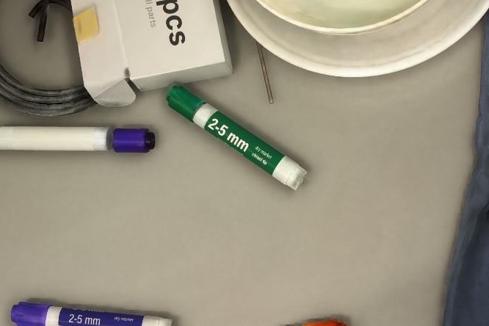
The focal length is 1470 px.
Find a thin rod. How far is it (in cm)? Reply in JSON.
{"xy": [268, 89], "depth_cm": 111.0}
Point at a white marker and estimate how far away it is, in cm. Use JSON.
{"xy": [21, 138], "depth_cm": 112.7}
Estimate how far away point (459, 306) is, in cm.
103.2
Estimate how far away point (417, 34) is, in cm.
108.6
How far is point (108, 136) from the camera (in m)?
1.117
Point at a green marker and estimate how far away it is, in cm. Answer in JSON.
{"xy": [283, 163], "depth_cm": 107.7}
